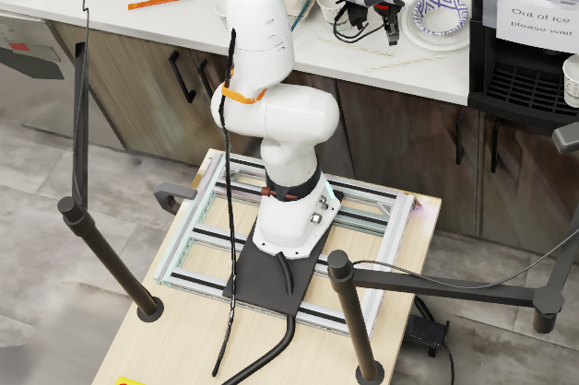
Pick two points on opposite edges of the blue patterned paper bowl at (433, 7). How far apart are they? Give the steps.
Actual size ≈ 14.6 cm
Edge pixels: (413, 15), (467, 15)
Apparent size = 467 − 413 = 54 px
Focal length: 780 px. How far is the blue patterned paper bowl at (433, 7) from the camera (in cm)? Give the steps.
Distance from the camera = focal length × actual size ÷ apparent size = 780 × 14.6 ÷ 54 = 210.9 cm
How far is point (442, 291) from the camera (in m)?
1.181
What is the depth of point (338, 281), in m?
1.193
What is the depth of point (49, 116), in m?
2.977
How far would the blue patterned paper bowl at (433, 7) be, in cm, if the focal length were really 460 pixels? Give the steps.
Distance from the camera = focal length × actual size ÷ apparent size = 460 × 14.6 ÷ 54 = 124.4 cm
